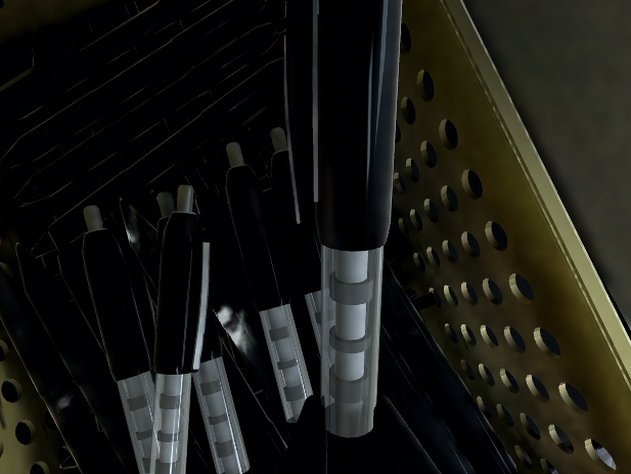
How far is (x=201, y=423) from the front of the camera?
6.18 inches

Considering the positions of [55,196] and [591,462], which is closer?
[591,462]

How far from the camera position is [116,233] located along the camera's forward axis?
188 millimetres

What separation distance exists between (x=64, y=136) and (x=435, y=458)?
187 millimetres

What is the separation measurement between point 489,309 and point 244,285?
78 mm

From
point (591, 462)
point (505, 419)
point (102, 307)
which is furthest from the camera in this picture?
point (505, 419)

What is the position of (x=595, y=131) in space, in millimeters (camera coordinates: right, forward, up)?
(104, 182, 39)

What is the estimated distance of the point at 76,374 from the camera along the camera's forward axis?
157mm

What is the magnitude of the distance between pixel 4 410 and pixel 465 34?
17.5 centimetres

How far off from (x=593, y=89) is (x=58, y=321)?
0.654 ft

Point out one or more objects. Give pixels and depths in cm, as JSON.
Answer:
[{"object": "black pen", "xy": [131, 341], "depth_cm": 15.0}]

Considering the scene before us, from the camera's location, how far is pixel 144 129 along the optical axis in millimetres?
203

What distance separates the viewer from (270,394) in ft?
0.523

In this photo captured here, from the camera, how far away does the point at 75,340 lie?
0.521 ft

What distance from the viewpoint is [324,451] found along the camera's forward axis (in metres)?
0.073

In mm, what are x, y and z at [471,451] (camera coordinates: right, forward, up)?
(52, 162, -71)

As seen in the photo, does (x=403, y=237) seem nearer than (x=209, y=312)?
No

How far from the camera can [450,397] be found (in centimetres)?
16.0
